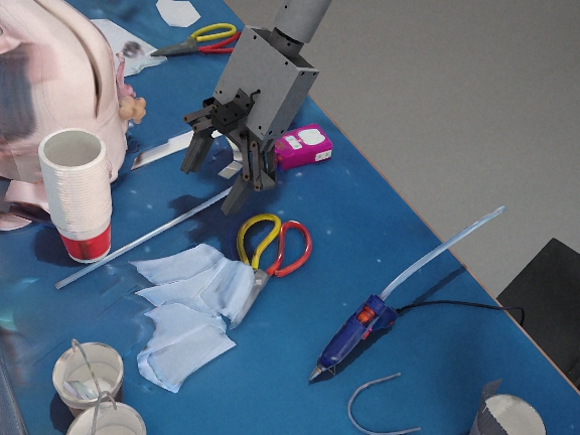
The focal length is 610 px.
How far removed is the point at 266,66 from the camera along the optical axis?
67.7 centimetres

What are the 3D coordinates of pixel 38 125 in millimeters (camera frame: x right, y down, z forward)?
(-326, -120, 804)

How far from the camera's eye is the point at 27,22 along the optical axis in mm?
739

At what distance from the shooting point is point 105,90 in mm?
822

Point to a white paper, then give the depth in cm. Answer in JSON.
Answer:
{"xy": [170, 15], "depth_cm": 125.4}

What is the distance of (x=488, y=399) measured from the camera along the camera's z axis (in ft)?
2.14

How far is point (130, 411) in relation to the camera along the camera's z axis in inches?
24.06

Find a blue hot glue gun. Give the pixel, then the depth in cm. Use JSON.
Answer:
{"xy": [341, 342], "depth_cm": 70.1}

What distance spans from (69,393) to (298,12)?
47.5 centimetres

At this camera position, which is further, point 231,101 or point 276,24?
point 231,101

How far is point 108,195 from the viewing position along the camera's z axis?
2.465ft

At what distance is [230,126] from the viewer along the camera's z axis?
2.275ft

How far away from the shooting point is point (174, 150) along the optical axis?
38.44 inches

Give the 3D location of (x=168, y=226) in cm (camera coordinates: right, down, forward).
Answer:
(-17.0, 1.2, 86.3)

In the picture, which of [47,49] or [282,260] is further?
[282,260]

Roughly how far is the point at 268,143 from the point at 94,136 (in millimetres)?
205

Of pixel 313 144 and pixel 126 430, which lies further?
pixel 313 144

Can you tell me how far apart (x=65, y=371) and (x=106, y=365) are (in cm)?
4.3

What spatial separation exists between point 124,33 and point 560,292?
1048 mm
